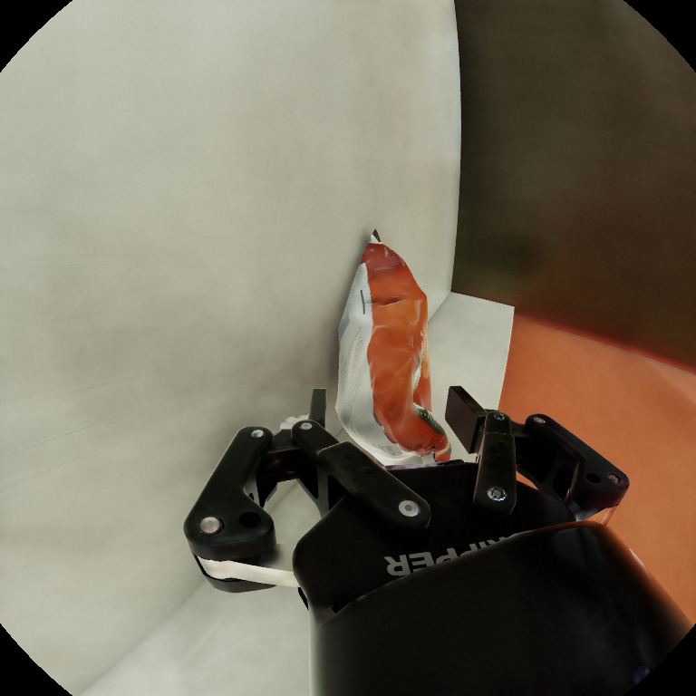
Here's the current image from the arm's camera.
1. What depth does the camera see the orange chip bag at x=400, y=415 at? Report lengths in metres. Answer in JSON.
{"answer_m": 0.107}
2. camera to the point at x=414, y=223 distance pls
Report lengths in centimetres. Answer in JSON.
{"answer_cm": 24.9}
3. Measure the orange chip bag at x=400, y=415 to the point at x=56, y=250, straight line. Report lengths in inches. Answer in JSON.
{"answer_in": 4.6}
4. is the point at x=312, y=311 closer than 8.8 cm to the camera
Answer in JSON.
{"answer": false}
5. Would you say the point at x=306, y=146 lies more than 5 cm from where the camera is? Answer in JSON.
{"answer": true}
